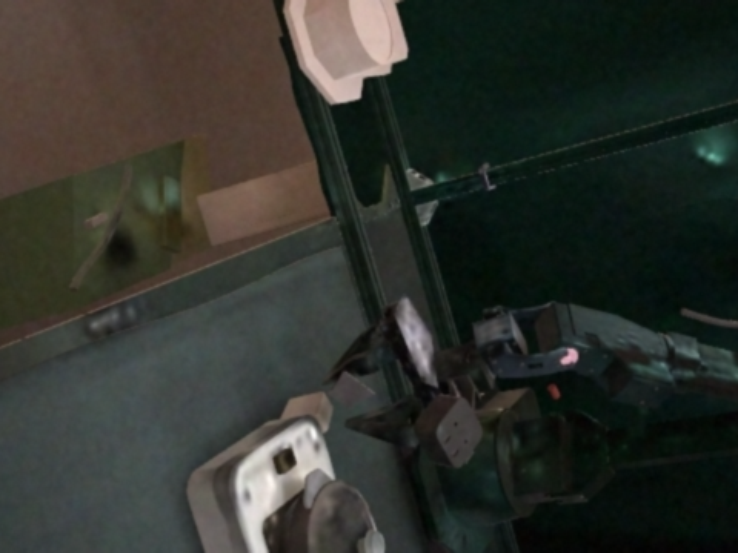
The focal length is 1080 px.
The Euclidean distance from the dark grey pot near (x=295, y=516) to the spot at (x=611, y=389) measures 29.5 centimeters.
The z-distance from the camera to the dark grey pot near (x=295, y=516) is 90.4 centimeters.
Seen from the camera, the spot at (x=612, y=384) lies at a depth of 94.6 centimeters.
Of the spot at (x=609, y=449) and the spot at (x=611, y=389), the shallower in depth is the spot at (x=611, y=389).
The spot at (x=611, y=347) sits 92.8 centimeters from the camera.
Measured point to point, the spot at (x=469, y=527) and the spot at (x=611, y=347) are 41.0 centimeters apart.
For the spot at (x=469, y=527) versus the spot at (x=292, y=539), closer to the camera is the spot at (x=292, y=539).
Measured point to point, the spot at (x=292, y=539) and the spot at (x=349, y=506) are 6.2 centimeters apart.
